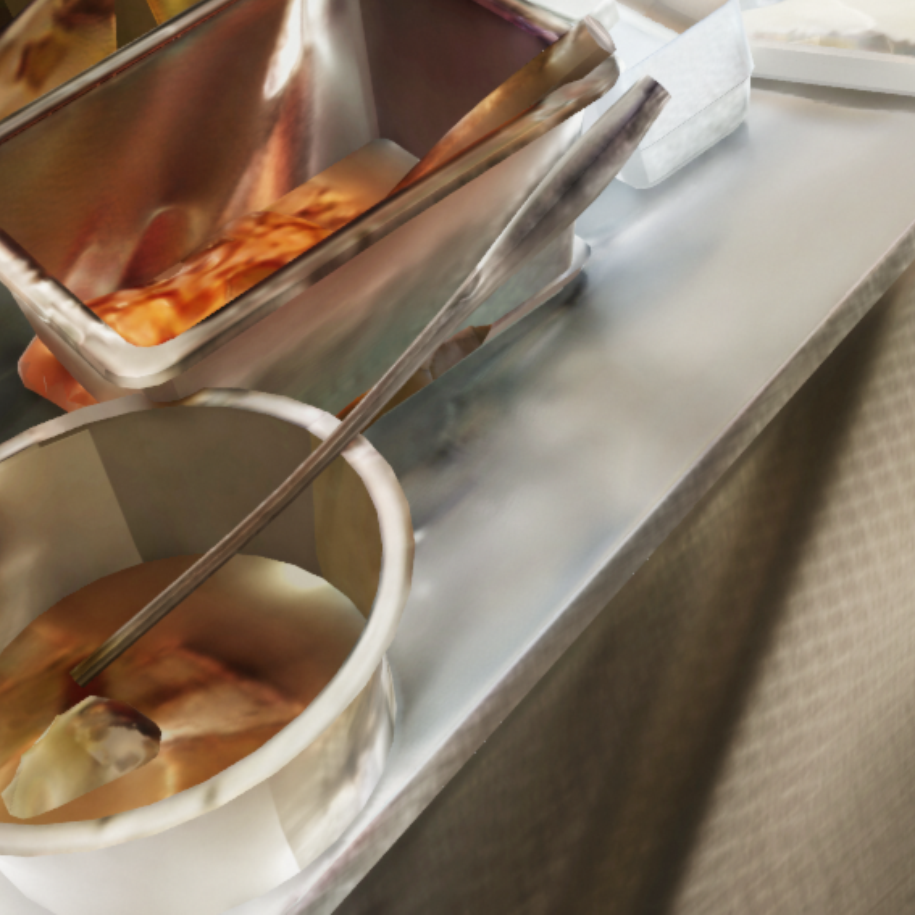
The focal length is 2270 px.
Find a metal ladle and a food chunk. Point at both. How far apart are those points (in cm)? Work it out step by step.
Metal ladle: pixel (580, 170), depth ≈ 107.8 cm
Food chunk: pixel (99, 757), depth ≈ 107.5 cm
Gap in the image plane ≈ 36.0 cm
Depth gap = 107.8 - 107.5 = 0.3 cm
Distance = sqrt(gap in the image plane^2 + depth gap^2) = sqrt(36.0^2 + 0.3^2) = 36.0 cm
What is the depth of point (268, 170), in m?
1.386
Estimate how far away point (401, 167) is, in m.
1.398
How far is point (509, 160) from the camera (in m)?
1.204
